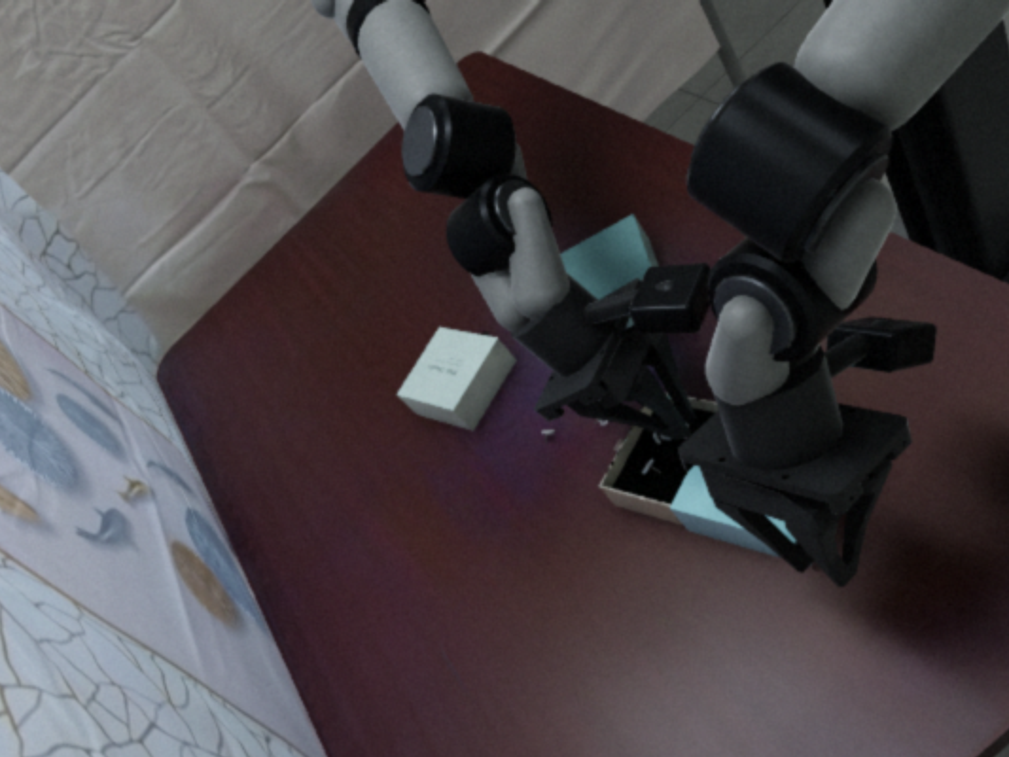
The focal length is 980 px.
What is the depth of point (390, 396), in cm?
99.5
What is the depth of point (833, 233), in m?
0.40
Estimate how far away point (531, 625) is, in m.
0.75
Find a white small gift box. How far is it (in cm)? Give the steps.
Position in the image: (470, 373)
Endpoints: (432, 417), (484, 331)
Size in the image = √((484 - 432)² + (417 - 331)²) = 100 px
Physical size ≈ 9.8 cm
Distance = focal length · physical size / size in the image = 980 · 9.8 / 100 = 96.0 cm
